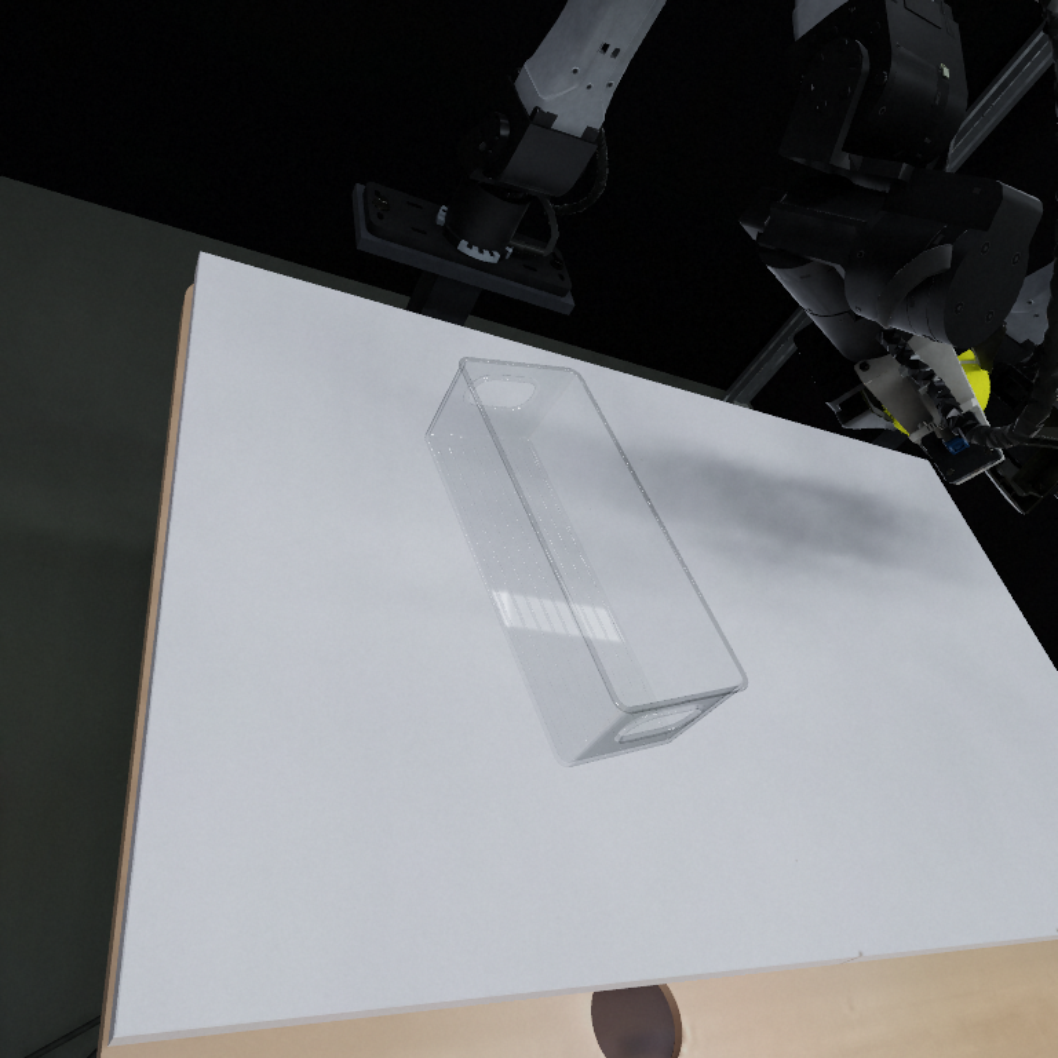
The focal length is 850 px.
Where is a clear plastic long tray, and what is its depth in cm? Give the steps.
Pixel: (642, 621)
Edge pixels: (450, 382), (651, 747)
Span in pixels = √((651 − 450)² + (747 − 382)²) = 417 px
Physical span ≈ 26.3 cm
Depth = focal length × physical span ÷ span in pixels = 850 × 26.3 ÷ 417 = 53.6 cm
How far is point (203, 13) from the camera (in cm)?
139.4
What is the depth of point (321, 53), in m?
1.48
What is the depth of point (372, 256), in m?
1.81
